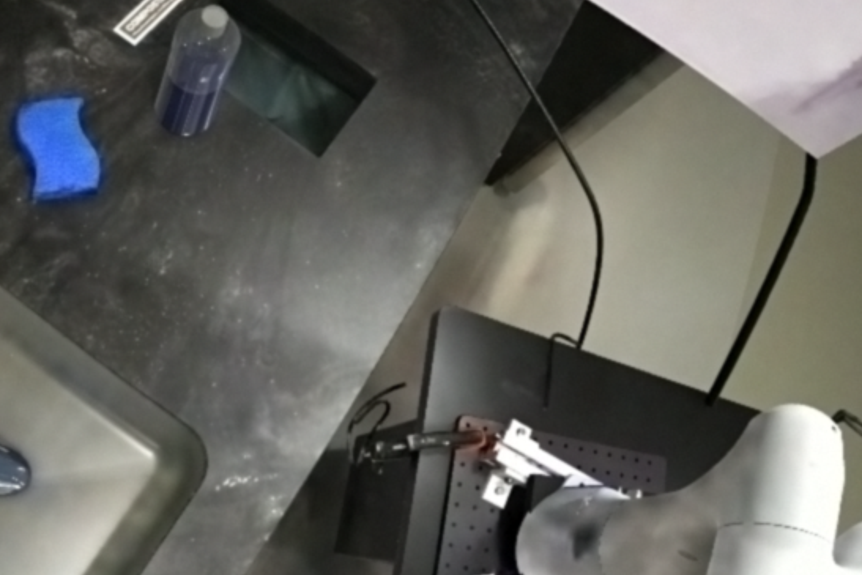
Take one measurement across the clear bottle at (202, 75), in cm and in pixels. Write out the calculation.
Real size ≈ 6.1 cm
Endpoints: (167, 64), (225, 83)
Size in the image = √((225 - 167)² + (83 - 64)²) = 61 px
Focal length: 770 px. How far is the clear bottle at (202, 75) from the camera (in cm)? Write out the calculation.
Distance = focal length × real size / size in the image = 770 × 6.1 / 61 = 77.0 cm
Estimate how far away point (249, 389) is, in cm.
75.4
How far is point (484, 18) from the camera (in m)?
0.957
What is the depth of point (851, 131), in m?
0.423
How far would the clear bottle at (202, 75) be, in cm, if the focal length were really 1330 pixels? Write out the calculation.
Distance = focal length × real size / size in the image = 1330 × 6.1 / 61 = 133.0 cm
